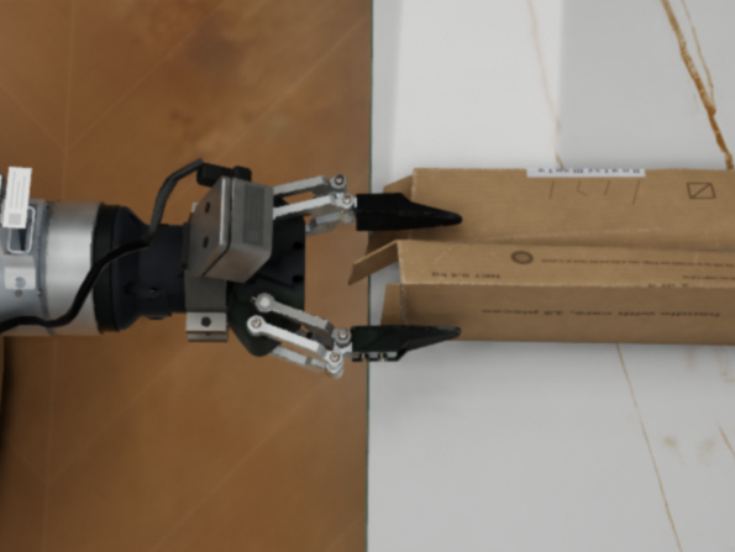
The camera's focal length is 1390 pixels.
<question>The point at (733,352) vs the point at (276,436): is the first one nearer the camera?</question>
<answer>yes</answer>
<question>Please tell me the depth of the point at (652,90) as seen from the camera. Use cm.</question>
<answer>83.7 centimeters</answer>
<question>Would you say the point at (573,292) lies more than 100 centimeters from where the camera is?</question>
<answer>no</answer>
